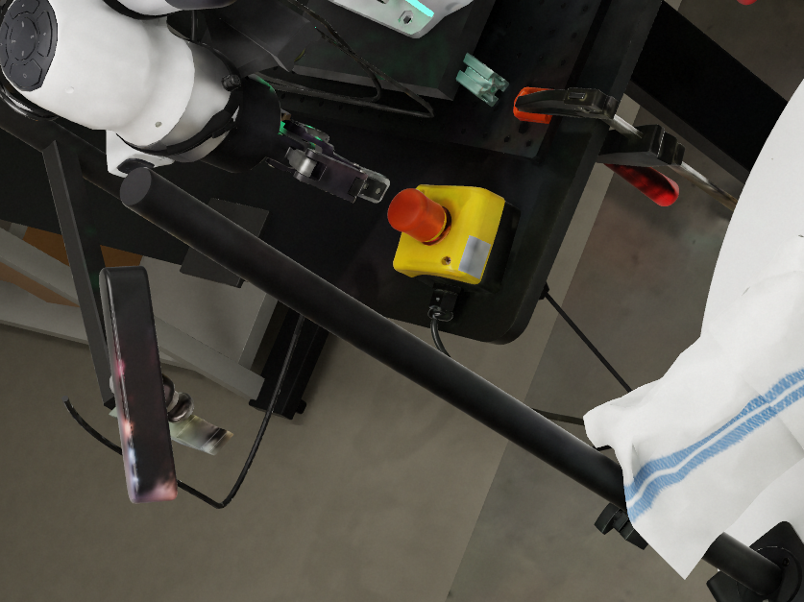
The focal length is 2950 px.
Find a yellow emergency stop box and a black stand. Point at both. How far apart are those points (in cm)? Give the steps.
Yellow emergency stop box: pixel (470, 223), depth ≈ 242.3 cm
Black stand: pixel (268, 276), depth ≈ 188.1 cm
Gap in the image plane ≈ 16.1 cm
Depth gap = 242.3 − 188.1 = 54.2 cm
Straight-line distance = √(gap in the image plane² + depth gap²) = √(16.1² + 54.2²) = 56.5 cm
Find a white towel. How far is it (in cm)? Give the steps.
Location: (673, 491)
Edges: (695, 342), (799, 461)
Apparent size = √((799 − 695)² + (461 − 342)²) = 158 px
True size ≈ 12.1 cm
Depth = focal length × true size / apparent size = 2950 × 12.1 / 158 = 225.9 cm
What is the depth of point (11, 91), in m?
2.951
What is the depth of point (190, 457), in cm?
382.6
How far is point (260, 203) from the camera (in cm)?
266.9
